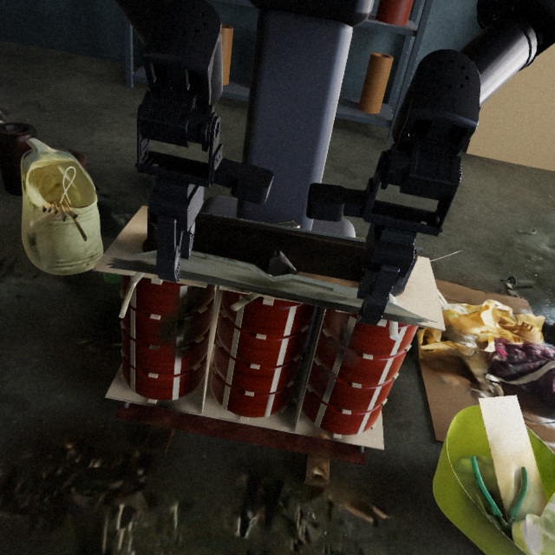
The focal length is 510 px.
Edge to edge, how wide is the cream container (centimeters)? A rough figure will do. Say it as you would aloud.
twenty-one centimetres
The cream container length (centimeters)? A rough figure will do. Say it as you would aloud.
thirty-seven centimetres
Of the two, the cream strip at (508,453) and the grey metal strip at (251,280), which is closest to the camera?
the grey metal strip
